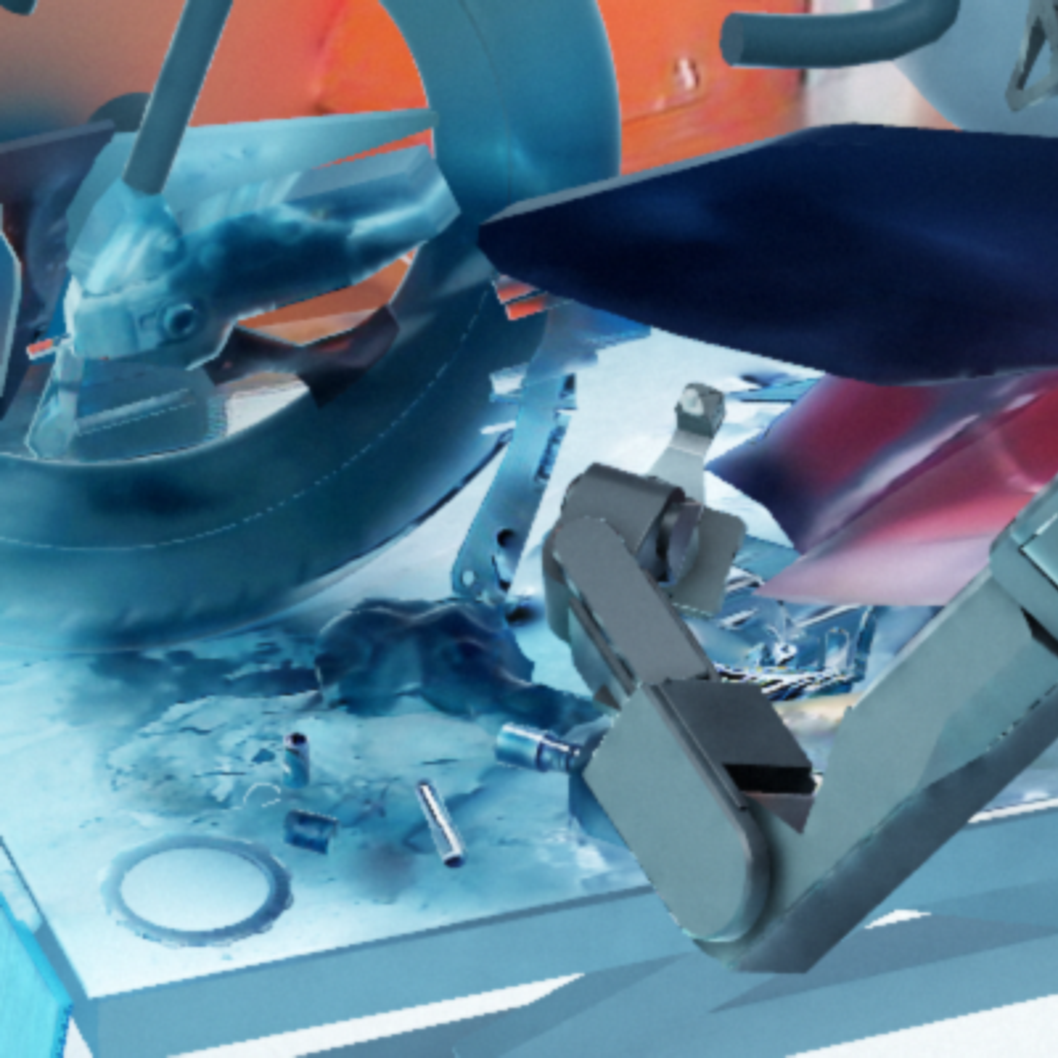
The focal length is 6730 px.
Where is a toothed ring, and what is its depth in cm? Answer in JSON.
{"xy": [104, 882], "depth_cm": 418.0}
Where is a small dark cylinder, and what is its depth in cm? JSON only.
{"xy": [305, 837], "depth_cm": 421.1}
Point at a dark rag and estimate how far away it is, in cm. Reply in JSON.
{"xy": [395, 678], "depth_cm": 435.8}
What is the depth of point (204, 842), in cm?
422.1
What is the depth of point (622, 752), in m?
4.026
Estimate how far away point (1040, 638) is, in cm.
380.2
